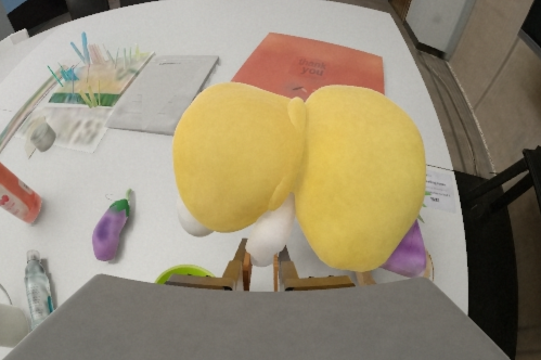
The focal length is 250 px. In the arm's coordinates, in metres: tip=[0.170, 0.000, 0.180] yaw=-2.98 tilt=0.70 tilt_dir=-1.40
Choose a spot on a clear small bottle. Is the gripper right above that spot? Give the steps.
Clear small bottle: at (34, 295)
Going straight down, the gripper lands at: (266, 277)
Error right in the picture ≈ -0.334 m
Error up in the picture ≈ -0.082 m
Picture right, in the arm's axes = (cos(yaw), sin(yaw)) = (cos(-2.98), sin(-2.98)) = (-0.987, -0.161)
Picture up, in the arm's axes = (-sin(yaw), cos(yaw)) = (0.161, -0.987)
Move = error right * picture right + error up * picture up = -0.334 * (-0.987, -0.161) + (-0.082) * (0.161, -0.987) = (0.316, 0.135) m
New position = tip + move = (0.170, 0.000) + (0.316, 0.135) = (0.486, 0.135) m
Length of the move = sqrt(0.316^2 + 0.135^2) = 0.344 m
Lined up (within 0.02 m)? 0.344 >= 0.02, so no
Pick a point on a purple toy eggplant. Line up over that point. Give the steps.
Purple toy eggplant: at (104, 233)
Going straight down, the gripper lands at: (266, 277)
Error right in the picture ≈ -0.219 m
Error up in the picture ≈ 0.035 m
Picture right, in the arm's axes = (cos(yaw), sin(yaw)) = (cos(-2.98), sin(-2.98)) = (-0.987, -0.161)
Picture up, in the arm's axes = (-sin(yaw), cos(yaw)) = (0.161, -0.987)
Move = error right * picture right + error up * picture up = -0.219 * (-0.987, -0.161) + 0.035 * (0.161, -0.987) = (0.222, 0.001) m
New position = tip + move = (0.170, 0.000) + (0.222, 0.001) = (0.392, 0.001) m
Length of the move = sqrt(0.222^2 + 0.001^2) = 0.222 m
Lined up to begin with (within 0.02 m)? 0.222 >= 0.02, so no
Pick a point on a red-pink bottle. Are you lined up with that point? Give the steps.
Red-pink bottle: at (21, 207)
Going straight down, the gripper lands at: (266, 277)
Error right in the picture ≈ -0.425 m
Error up in the picture ≈ 0.049 m
Picture right, in the arm's axes = (cos(yaw), sin(yaw)) = (cos(-2.98), sin(-2.98)) = (-0.987, -0.161)
Picture up, in the arm's axes = (-sin(yaw), cos(yaw)) = (0.161, -0.987)
Move = error right * picture right + error up * picture up = -0.425 * (-0.987, -0.161) + 0.049 * (0.161, -0.987) = (0.427, 0.020) m
New position = tip + move = (0.170, 0.000) + (0.427, 0.020) = (0.597, 0.020) m
Length of the move = sqrt(0.427^2 + 0.020^2) = 0.427 m
Lined up (within 0.02 m)? 0.427 >= 0.02, so no
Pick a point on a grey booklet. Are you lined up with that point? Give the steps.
Grey booklet: at (151, 101)
Going straight down, the gripper lands at: (266, 277)
Error right in the picture ≈ -0.233 m
Error up in the picture ≈ 0.313 m
Picture right, in the arm's axes = (cos(yaw), sin(yaw)) = (cos(-2.98), sin(-2.98)) = (-0.987, -0.161)
Picture up, in the arm's axes = (-sin(yaw), cos(yaw)) = (0.161, -0.987)
Move = error right * picture right + error up * picture up = -0.233 * (-0.987, -0.161) + 0.313 * (0.161, -0.987) = (0.280, -0.271) m
New position = tip + move = (0.170, 0.000) + (0.280, -0.271) = (0.450, -0.271) m
Length of the move = sqrt(0.280^2 + (-0.271)^2) = 0.390 m
Lined up (within 0.02 m)? 0.390 >= 0.02, so no
